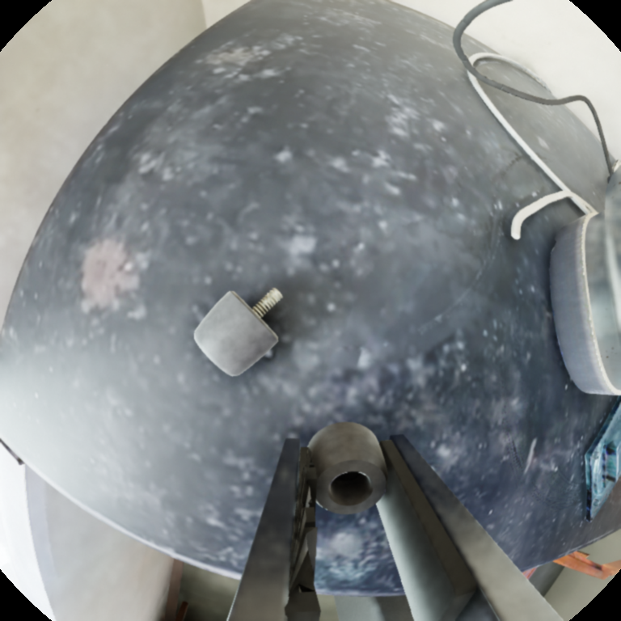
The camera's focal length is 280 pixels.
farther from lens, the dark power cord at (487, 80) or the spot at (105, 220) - the dark power cord at (487, 80)
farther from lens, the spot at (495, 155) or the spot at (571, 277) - the spot at (495, 155)
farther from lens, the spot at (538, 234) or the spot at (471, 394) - the spot at (538, 234)
